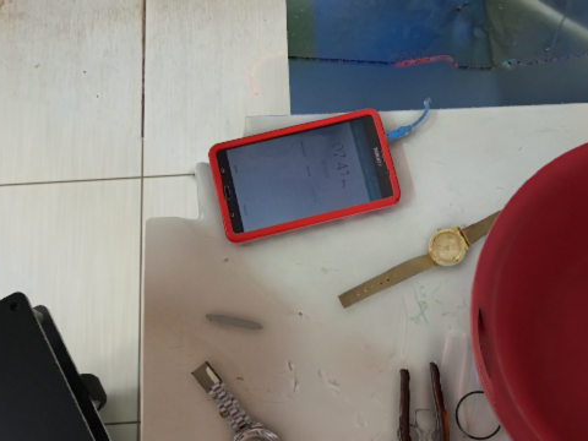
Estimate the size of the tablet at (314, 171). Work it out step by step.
Real size ≈ 18.5 cm
Opposite edges: (216, 196), (390, 153)
Size in pixels = √((390 - 216)² + (196 - 153)²) = 179 px
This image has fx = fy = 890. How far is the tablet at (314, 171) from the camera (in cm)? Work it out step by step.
Distance = focal length · real size / size in pixels = 890 · 18.5 / 179 = 92.0 cm
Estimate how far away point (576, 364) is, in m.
0.885
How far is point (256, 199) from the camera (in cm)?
92.0
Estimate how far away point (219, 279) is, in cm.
91.1
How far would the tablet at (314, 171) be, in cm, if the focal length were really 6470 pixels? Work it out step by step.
Distance = focal length · real size / size in pixels = 6470 · 18.5 / 179 = 668.7 cm
